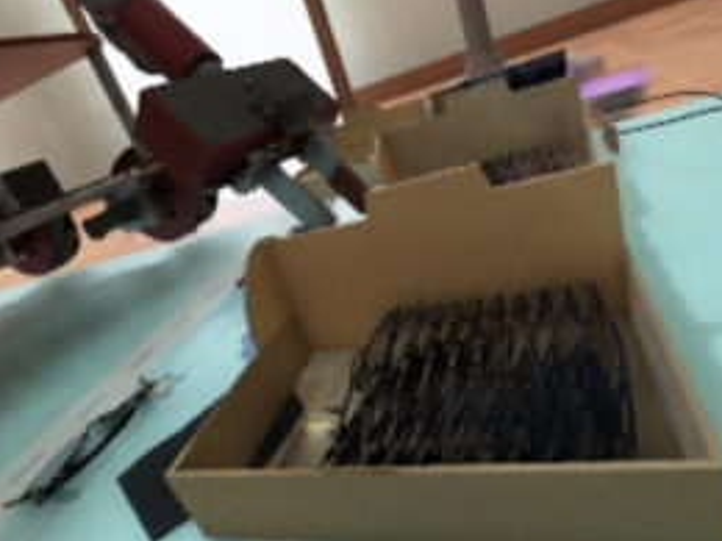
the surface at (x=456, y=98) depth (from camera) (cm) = 57
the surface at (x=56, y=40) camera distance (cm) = 59
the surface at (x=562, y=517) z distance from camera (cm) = 18
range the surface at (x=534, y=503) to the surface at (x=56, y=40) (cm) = 70
